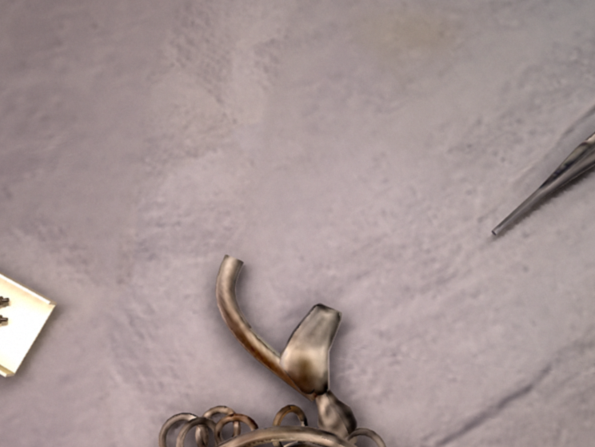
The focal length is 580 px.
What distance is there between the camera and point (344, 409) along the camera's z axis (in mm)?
95

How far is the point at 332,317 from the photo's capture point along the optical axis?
0.098 m

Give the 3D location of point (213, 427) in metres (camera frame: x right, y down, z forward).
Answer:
(-0.014, 0.034, 0.097)

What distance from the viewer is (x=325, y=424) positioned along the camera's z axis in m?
0.094

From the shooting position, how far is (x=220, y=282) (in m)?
0.100

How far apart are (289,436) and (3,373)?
48mm

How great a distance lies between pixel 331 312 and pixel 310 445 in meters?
0.022

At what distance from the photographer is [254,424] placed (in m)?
0.095

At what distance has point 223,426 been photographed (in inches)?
3.74

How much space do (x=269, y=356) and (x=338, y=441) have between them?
0.018m

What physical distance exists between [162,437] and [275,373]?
0.070 feet

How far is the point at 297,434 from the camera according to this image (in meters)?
0.091

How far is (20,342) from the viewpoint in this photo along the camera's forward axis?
100mm

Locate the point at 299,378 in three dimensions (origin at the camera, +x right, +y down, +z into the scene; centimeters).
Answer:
(0.0, 2.6, 9.6)
